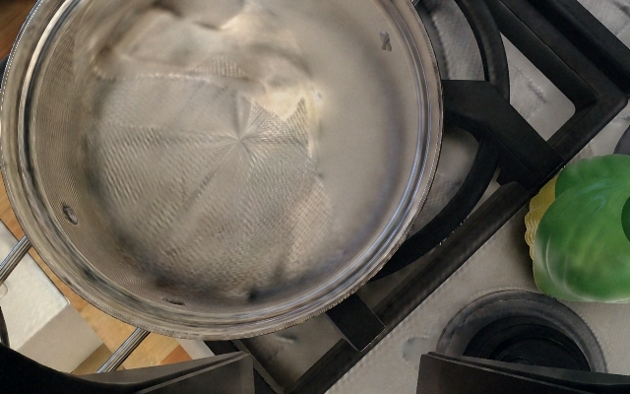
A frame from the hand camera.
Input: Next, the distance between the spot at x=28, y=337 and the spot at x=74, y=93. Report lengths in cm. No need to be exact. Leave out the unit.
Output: 8
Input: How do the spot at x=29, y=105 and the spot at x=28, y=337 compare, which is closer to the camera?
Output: spot at x=29, y=105
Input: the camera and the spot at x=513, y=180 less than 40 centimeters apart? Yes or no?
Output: Yes
